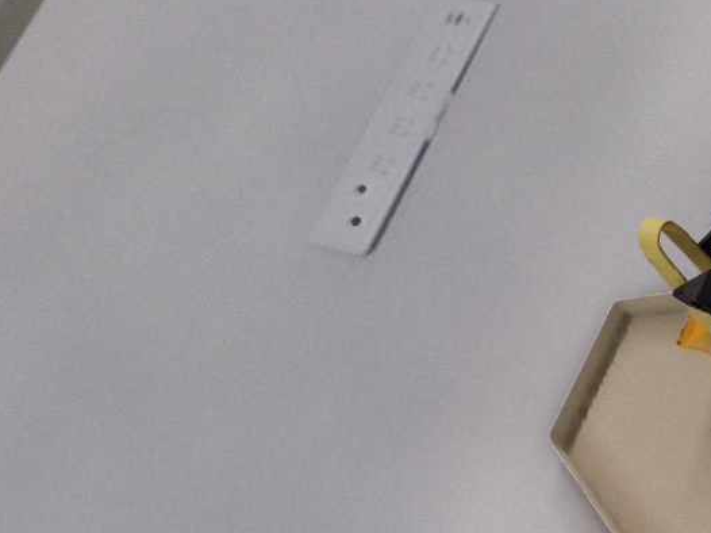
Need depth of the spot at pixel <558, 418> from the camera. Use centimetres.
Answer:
68.4 cm
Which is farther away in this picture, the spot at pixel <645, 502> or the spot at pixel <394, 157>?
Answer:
the spot at pixel <394, 157>
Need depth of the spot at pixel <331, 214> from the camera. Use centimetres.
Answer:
88.5 cm
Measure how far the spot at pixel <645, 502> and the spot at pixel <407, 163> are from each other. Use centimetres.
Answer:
37.7 cm
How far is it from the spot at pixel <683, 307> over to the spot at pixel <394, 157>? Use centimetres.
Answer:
31.1 cm
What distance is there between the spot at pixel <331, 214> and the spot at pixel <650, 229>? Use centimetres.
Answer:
41.0 cm
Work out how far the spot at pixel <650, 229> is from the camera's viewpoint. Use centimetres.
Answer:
52.4 cm
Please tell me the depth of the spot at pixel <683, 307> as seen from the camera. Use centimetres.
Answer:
70.1 cm
